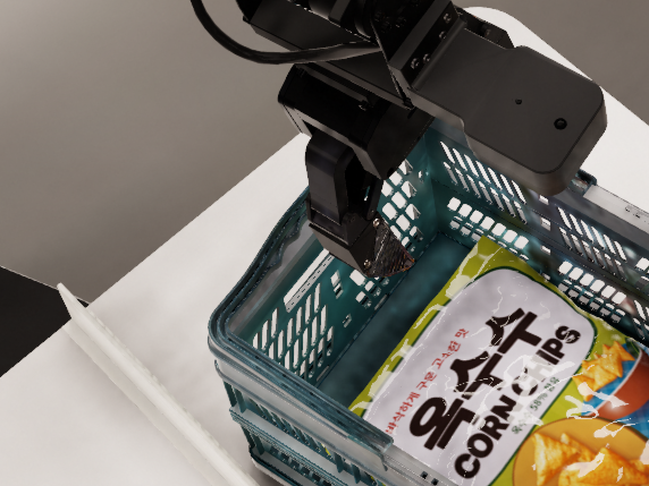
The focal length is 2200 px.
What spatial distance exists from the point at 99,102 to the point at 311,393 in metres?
1.267

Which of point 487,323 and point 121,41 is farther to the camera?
point 121,41

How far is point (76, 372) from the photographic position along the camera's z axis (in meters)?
1.378

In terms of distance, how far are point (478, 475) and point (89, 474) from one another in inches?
9.77

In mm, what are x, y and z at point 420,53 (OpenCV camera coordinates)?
(42, -82, 952)

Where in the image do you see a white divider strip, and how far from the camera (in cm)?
(129, 377), 136.5 cm

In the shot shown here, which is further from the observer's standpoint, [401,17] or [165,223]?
[165,223]

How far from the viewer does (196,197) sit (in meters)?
2.317

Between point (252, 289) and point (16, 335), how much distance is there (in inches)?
29.38

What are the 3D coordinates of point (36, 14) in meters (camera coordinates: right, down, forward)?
(-0.324, -0.258, 2.463)

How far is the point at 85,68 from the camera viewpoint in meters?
2.418

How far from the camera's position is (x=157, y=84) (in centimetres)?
239.5

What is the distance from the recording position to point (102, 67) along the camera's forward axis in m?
2.415

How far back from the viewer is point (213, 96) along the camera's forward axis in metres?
2.377

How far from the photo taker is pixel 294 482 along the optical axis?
4.296 feet

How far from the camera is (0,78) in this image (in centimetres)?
242.6

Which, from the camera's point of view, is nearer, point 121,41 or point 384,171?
point 384,171

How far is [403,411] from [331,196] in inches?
10.30
